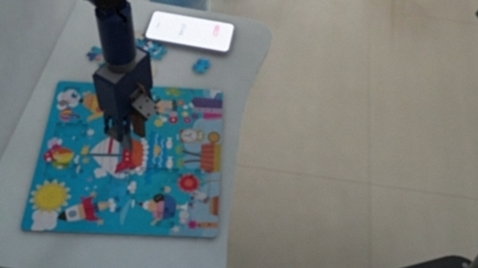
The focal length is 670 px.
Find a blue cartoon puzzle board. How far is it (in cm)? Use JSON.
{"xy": [175, 198], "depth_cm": 110.1}
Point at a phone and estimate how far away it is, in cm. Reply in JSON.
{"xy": [200, 32], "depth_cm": 135.0}
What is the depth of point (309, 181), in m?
2.062
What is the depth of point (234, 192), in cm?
200.7
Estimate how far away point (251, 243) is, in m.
1.905
